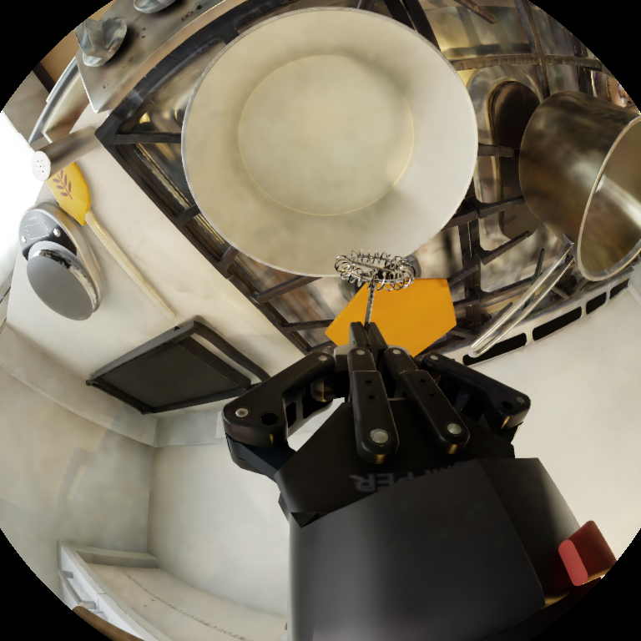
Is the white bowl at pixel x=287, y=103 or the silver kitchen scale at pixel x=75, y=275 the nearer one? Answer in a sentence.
Between the white bowl at pixel x=287, y=103 and the silver kitchen scale at pixel x=75, y=275, the one that comes first in depth is the white bowl.
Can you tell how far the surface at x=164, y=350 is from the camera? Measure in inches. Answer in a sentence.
Seen from the camera, the surface at x=164, y=350 lies at a depth of 16.7 in.
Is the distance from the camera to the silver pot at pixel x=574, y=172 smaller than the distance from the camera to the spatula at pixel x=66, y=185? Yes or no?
Yes
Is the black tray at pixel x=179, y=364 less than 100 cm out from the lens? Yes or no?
Yes
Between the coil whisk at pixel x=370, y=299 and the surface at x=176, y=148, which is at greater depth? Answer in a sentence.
Seen from the camera, of the coil whisk at pixel x=370, y=299 and the surface at x=176, y=148 the further one is the surface at x=176, y=148.
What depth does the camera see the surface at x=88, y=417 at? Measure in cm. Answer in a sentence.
The surface at x=88, y=417 is at a depth of 53.7 cm.
